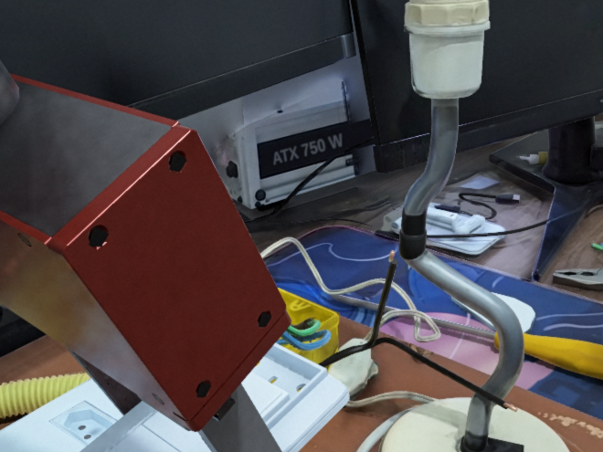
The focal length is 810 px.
Q: Which is closest to the camera between the desk lamp at (453, 21) and the black wire at (505, 404)?
A: The desk lamp.
Q: what depth is the spot at pixel (153, 433) at
A: 0.339 m.
Q: Compute the norm of the vector from the black wire at (505, 404) to the desk lamp at (453, 21).
A: 0.210 m.
